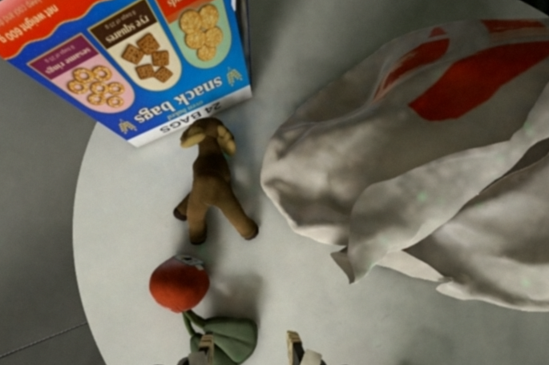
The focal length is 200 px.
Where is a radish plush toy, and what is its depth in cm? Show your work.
Position in the image: (181, 290)
Edge pixels: (166, 259), (242, 363)
Size in the image = sqrt((242 - 166)^2 + (363 - 259)^2) = 129 px
True size ≈ 16.9 cm
Distance from the camera = focal length * true size / size in the image = 200 * 16.9 / 129 = 26.2 cm
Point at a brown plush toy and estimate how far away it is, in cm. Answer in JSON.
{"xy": [216, 139], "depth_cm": 31.7}
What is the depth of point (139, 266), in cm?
33.8
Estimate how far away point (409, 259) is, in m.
0.241
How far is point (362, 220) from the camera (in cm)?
17.1
